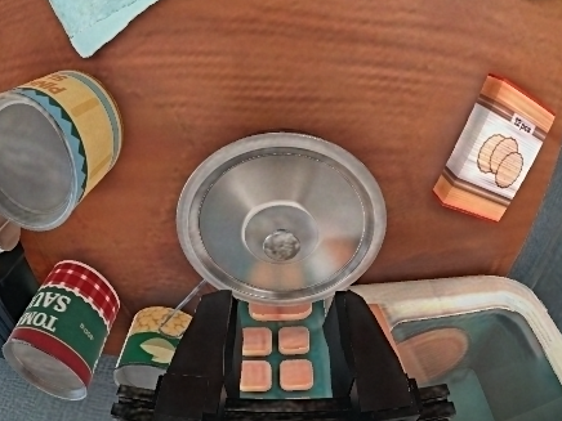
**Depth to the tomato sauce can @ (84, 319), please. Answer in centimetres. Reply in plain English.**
Measured from the camera, the tomato sauce can @ (84, 319) is 18 centimetres away.

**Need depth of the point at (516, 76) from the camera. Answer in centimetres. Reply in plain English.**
From the viewpoint of this photo, the point at (516, 76) is 14 centimetres away.

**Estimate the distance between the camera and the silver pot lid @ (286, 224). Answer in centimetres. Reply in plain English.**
The distance between the lens and the silver pot lid @ (286, 224) is 15 centimetres.

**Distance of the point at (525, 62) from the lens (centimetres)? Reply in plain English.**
The camera sees the point at (525, 62) at a depth of 13 centimetres.

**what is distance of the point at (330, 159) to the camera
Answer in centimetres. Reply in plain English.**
The distance from the camera to the point at (330, 159) is 13 centimetres.

